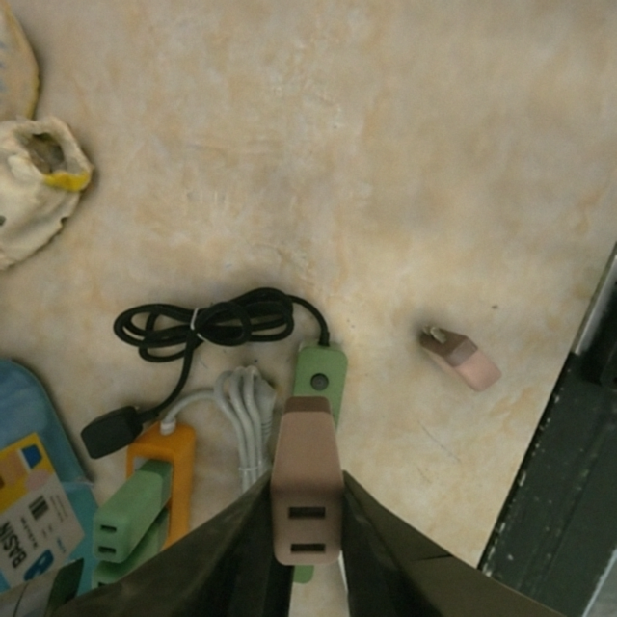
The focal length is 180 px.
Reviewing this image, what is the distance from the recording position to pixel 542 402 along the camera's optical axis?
0.630ft

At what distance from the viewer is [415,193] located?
177 millimetres

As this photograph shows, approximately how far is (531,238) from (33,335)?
0.531 metres

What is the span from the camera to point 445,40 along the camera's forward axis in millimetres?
163

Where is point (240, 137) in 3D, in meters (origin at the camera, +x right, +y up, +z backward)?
(-0.065, 0.165, -0.178)

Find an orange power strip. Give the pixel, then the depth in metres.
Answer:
(163, 445), 0.180 metres

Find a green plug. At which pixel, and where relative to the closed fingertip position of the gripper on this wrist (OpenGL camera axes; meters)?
(126, 526), offset (-0.133, -0.088, -0.050)

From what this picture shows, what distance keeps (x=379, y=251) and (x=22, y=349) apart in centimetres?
40.7

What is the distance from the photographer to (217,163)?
0.181 meters

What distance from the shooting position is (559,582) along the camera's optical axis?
0.209m

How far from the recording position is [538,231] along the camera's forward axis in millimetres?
176

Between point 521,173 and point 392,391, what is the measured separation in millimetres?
241

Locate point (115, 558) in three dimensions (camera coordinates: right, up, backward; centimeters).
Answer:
(-14.3, -18.5, -13.7)

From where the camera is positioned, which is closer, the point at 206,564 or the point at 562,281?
the point at 206,564

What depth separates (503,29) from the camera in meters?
0.161

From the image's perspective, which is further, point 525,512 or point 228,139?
point 525,512

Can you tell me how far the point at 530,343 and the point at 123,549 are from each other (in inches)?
15.42

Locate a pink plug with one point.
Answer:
[314, 497]

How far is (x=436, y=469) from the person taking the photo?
0.204 m
